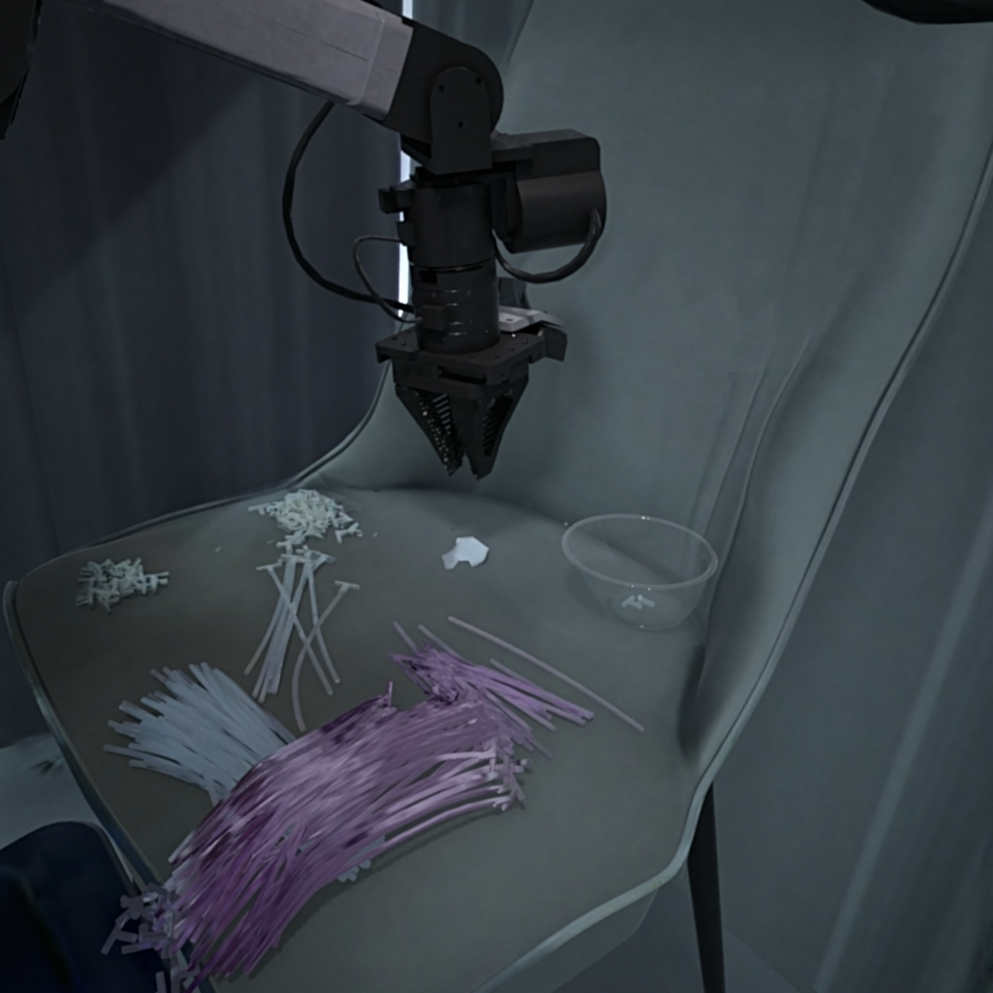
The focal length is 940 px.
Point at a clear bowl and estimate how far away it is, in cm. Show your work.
Location: (627, 551)
Edge pixels: (568, 528), (699, 599)
Size in the image = √((699 − 568)² + (599 − 528)²) = 149 px
Actual size ≈ 10.5 cm
Depth = focal length × actual size ÷ size in the image = 940 × 10.5 ÷ 149 = 66.2 cm
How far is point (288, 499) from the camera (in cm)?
75.3
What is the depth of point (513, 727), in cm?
54.9
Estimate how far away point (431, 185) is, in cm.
57.0
